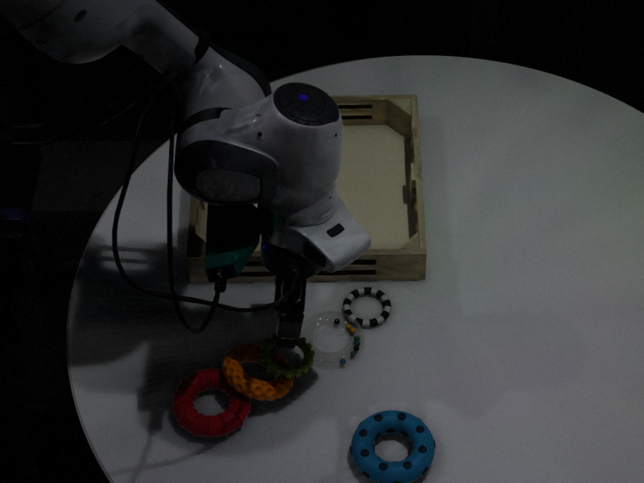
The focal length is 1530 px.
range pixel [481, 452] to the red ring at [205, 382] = 0.34 m
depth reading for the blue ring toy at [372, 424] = 1.78 m
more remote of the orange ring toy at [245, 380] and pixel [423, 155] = pixel [423, 155]
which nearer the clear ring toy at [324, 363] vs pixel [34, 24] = pixel [34, 24]
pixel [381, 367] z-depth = 1.86 m
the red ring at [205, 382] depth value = 1.83 m
